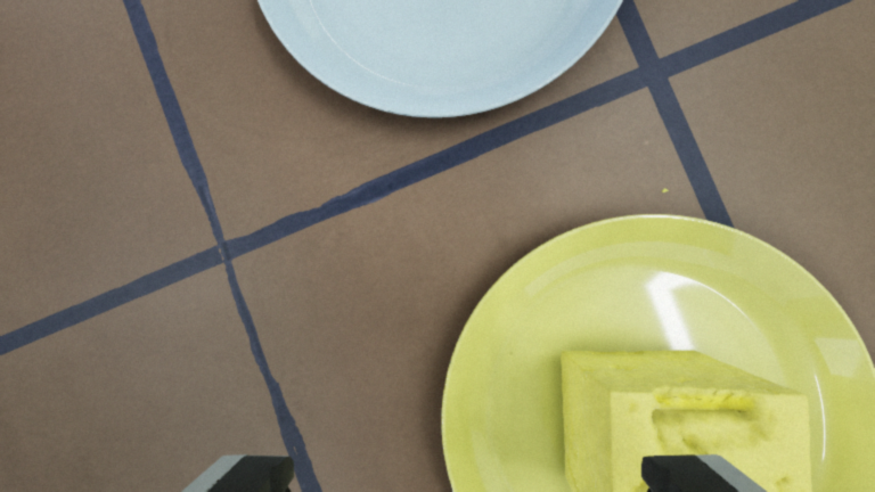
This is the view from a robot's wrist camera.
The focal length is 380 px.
What's the lateral misalignment of the surface at (299, 141) relative to the jaws in cm? Answer in JSON. Count left as positive. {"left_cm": 8.4}
What's the lateral misalignment of the surface at (657, 322) relative to the jaws in cm? Answer in JSON. Use signs: + is left. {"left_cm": -9.5}
Vertical offset of the surface at (299, 141) w.r.t. gripper axis, gripper frame. [cm] Answer in JSON. Use signs: + is up. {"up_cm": 10.9}
